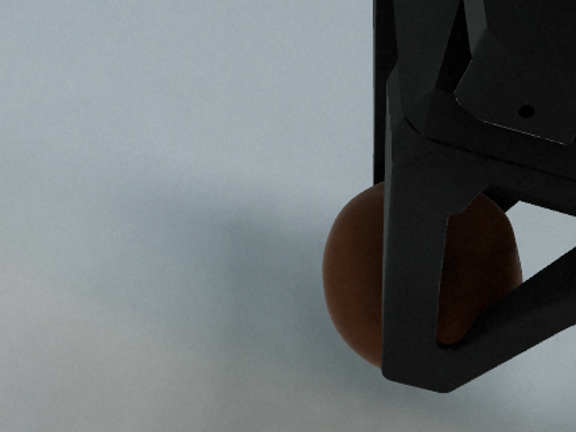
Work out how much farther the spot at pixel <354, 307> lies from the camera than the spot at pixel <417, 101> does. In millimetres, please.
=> 62 millimetres.
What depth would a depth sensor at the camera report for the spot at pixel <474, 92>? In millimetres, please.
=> 277 millimetres.
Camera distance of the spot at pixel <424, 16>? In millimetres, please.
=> 308 millimetres.
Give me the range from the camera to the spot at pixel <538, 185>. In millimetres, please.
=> 301 millimetres.
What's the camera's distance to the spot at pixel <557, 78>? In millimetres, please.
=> 273 millimetres.
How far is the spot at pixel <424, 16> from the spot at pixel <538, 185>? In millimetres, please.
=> 34 millimetres.
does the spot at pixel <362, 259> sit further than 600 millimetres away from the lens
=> No.
